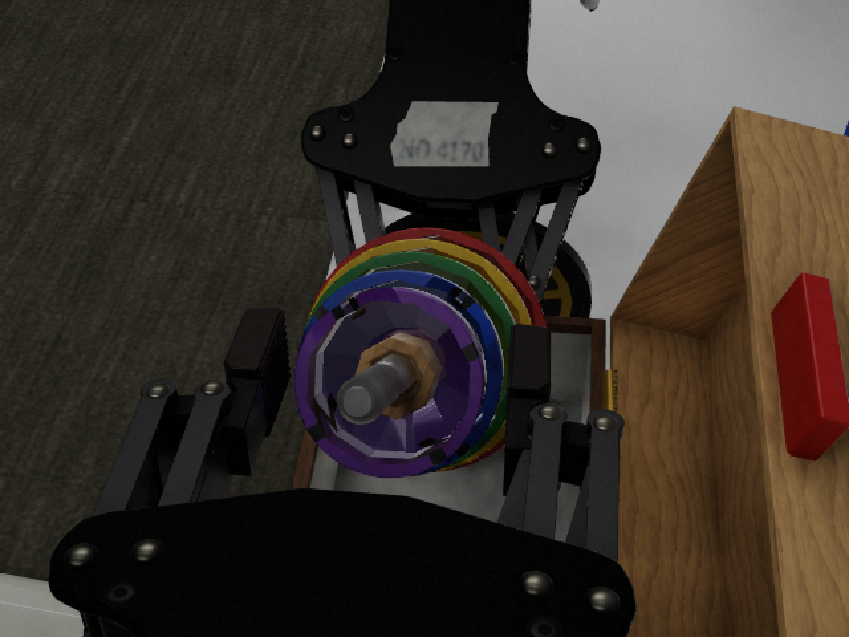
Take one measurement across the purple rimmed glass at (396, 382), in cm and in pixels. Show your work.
Real span ~ 3.8 cm
Opposite edges: (294, 382), (485, 382)
Span in pixels = 485 - 294 = 191 px
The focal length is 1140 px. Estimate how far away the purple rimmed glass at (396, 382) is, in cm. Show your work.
Depth = focal length * real span / span in pixels = 1140 * 3.8 / 191 = 22.7 cm
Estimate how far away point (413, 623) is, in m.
0.17
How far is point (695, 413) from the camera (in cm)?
39.5
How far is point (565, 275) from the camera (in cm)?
44.6
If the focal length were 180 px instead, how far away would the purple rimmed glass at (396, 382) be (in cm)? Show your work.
Depth = focal length * real span / span in pixels = 180 * 3.8 / 191 = 3.6 cm
